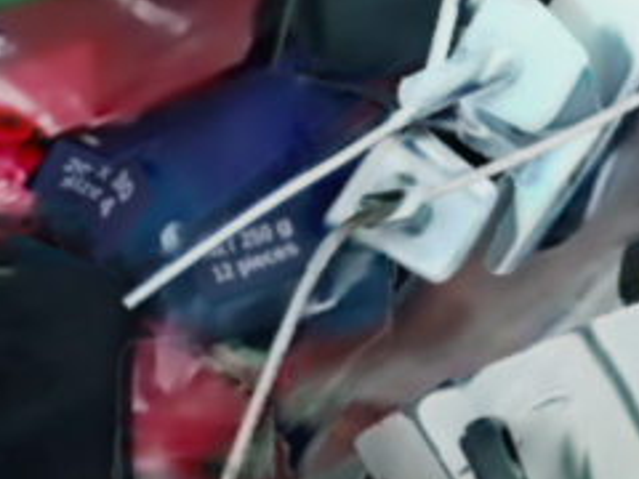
Comparing how far the surface at 190,371 and the surface at 525,405 are from the camera, the nearer is the surface at 525,405.
The surface at 216,296 lies at roughly 69.0 cm from the camera.
From where the picture was taken, the surface at 445,318 is about 73.5 cm away.
Seen from the camera, the white charger cord at 390,206 lies at a depth of 70.3 cm.
The surface at 323,107 lies at roughly 72.2 cm from the camera.
The surface at 485,115 lies at roughly 71.8 cm from the camera.
